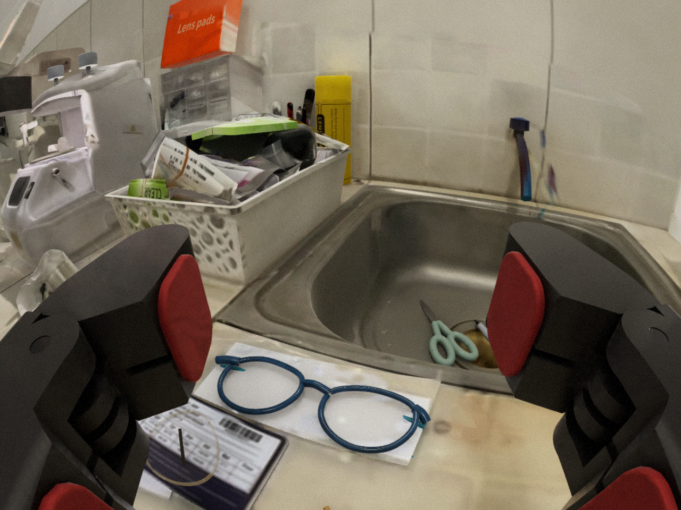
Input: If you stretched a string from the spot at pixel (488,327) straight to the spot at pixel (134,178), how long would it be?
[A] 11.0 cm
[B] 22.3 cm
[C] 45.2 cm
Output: [C] 45.2 cm
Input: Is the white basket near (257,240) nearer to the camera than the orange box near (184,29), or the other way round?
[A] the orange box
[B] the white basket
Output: [B] the white basket
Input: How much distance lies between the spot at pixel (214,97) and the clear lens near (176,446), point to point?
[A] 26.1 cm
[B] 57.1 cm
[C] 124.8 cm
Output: [B] 57.1 cm
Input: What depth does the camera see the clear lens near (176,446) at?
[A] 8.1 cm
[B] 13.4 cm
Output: [B] 13.4 cm
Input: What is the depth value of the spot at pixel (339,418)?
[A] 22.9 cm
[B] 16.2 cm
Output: [B] 16.2 cm
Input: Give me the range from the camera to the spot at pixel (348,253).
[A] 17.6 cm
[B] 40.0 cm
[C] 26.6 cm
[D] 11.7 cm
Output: [B] 40.0 cm
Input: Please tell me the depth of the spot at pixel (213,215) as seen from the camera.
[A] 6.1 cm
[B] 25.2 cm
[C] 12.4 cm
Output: [B] 25.2 cm
